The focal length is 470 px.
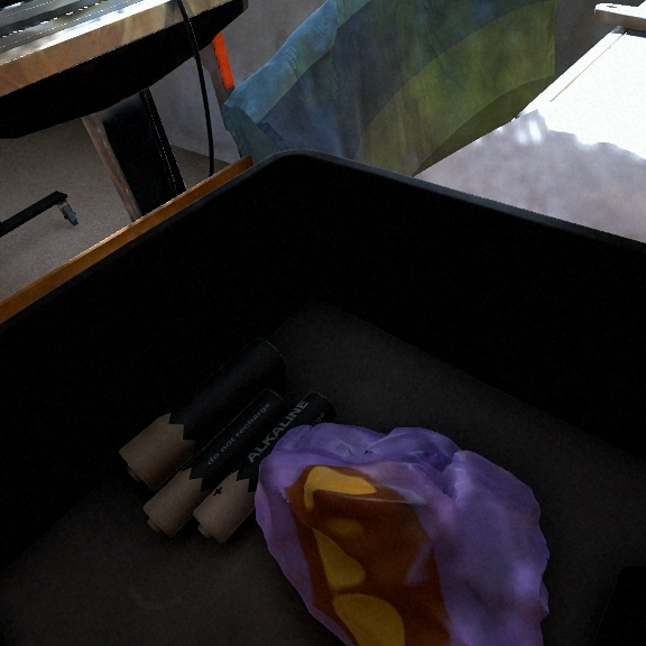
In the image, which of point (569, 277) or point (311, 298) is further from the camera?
point (311, 298)

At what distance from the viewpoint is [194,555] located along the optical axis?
110mm

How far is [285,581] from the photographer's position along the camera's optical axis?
0.339 ft

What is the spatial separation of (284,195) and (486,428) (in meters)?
0.092

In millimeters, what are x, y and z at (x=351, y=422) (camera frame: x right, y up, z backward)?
(8, -28, -130)

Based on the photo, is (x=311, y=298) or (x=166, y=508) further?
(x=311, y=298)

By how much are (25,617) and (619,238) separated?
0.159 metres

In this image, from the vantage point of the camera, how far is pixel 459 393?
5.26 inches

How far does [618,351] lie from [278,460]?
0.081 meters

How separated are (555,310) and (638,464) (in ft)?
0.140

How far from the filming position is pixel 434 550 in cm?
7.2

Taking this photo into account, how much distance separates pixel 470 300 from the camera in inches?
5.06

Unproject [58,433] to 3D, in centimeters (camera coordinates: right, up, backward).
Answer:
(-6.7, -2.8, -11.7)

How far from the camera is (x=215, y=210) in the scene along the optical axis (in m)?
0.133

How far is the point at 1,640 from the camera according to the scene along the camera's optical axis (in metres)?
0.102

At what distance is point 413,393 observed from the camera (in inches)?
5.32

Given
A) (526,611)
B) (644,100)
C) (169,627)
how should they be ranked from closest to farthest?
(526,611), (169,627), (644,100)

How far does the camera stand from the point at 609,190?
20.3 centimetres

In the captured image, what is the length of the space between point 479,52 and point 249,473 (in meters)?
0.589

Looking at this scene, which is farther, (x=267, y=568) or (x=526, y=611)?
(x=267, y=568)

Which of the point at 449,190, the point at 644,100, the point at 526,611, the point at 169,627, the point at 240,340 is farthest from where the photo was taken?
the point at 644,100

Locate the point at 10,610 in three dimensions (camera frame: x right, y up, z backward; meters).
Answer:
(-0.073, -0.067, -0.107)

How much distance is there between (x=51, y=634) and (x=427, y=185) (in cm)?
14.1
